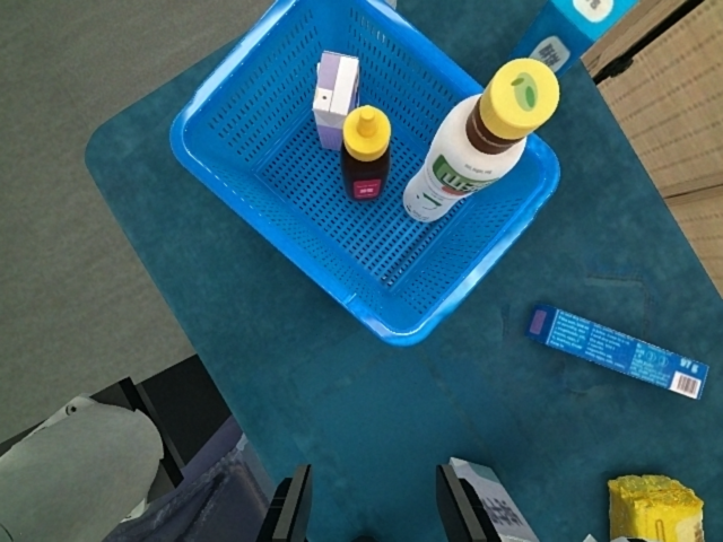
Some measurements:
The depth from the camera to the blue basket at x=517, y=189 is 29.9 cm.
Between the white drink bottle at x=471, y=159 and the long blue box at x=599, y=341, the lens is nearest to the white drink bottle.
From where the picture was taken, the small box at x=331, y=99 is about 27.8 cm away.
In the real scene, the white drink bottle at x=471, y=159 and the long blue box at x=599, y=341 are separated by 32.3 cm, point to point.
